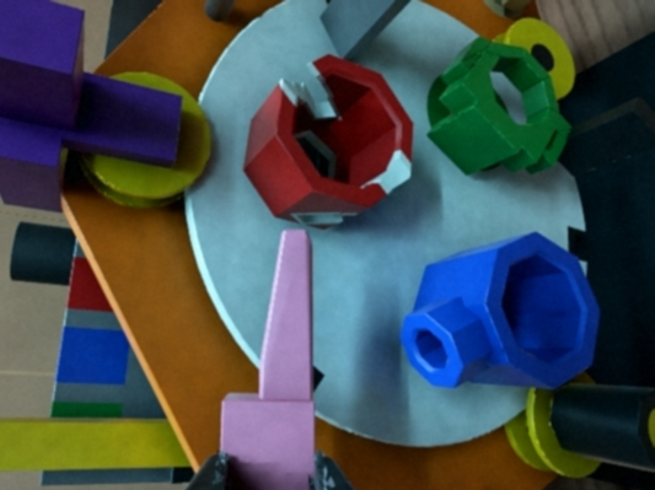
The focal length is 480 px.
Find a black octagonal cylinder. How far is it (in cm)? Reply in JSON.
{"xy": [596, 434], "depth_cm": 13.6}
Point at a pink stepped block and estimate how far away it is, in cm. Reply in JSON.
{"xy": [279, 450], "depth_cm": 8.1}
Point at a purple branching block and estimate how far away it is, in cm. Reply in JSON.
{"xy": [146, 147], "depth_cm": 11.6}
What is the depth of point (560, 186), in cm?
17.9
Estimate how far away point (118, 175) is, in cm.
11.9
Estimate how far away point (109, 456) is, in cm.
13.3
